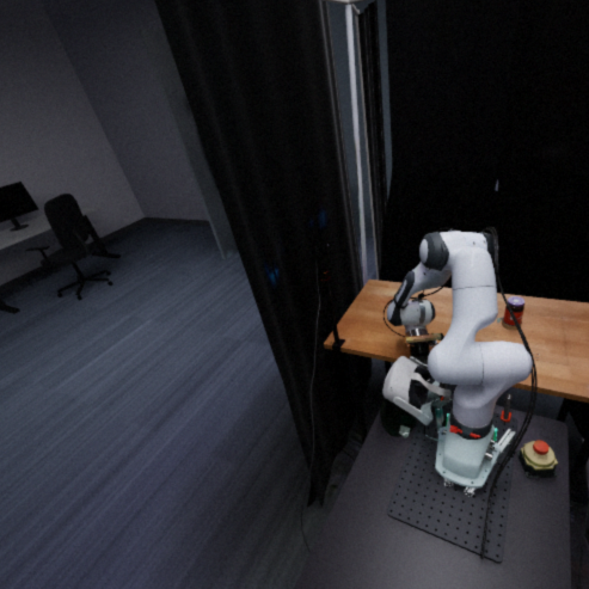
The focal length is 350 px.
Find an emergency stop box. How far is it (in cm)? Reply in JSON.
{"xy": [544, 466], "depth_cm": 99.2}
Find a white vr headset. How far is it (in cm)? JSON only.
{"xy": [400, 376], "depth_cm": 111.0}
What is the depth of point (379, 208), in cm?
237.3
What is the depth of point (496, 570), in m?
0.858
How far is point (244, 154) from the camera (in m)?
1.009
